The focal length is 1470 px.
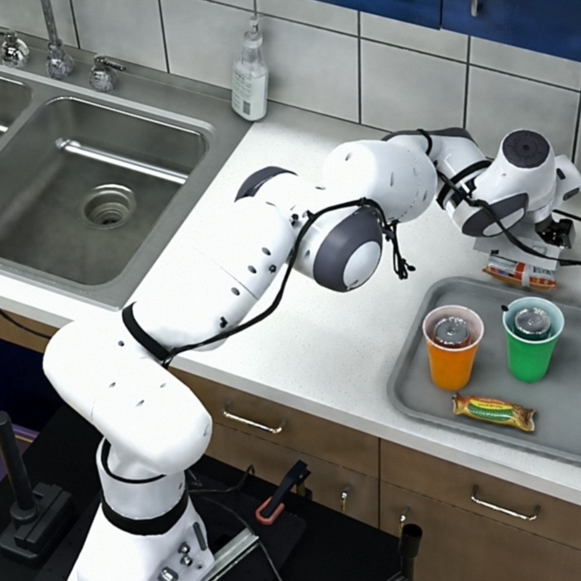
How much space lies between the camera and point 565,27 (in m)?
1.912

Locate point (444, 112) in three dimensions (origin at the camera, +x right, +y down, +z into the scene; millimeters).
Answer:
(276, -318, 2619)

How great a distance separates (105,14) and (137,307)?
3.782 feet

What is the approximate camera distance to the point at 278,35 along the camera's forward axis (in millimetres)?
2660

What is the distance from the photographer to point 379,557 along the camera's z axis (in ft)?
6.897

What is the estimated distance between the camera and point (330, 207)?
1.848 metres

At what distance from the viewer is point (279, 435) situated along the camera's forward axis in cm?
246.6

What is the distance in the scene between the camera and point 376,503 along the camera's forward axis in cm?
248.8

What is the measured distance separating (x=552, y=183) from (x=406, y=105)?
502 millimetres

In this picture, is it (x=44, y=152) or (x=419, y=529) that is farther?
(x=44, y=152)

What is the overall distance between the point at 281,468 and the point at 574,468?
0.562 metres

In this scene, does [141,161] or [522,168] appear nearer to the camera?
[522,168]

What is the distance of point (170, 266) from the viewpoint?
2.507 metres

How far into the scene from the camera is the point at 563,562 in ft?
7.769

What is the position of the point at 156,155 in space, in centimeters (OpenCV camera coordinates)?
(-25.7, -26.1, 282.7)

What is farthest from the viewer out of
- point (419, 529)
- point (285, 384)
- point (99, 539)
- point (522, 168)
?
point (285, 384)

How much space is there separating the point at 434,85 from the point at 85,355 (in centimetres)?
102.6
